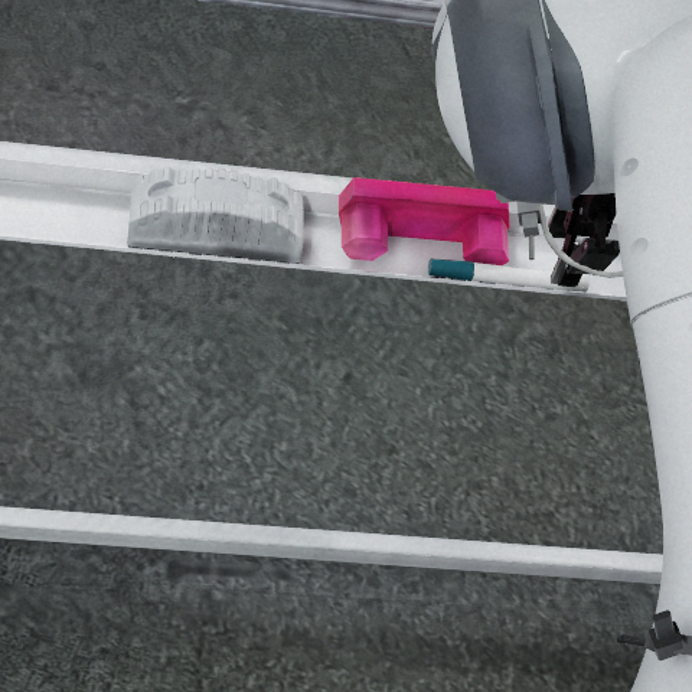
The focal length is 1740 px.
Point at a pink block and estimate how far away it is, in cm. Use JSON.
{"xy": [366, 241], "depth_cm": 141.1}
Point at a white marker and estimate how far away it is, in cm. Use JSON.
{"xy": [509, 276], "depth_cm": 143.5}
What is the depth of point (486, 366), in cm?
233.8
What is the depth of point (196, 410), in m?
2.191
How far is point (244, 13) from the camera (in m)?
2.831
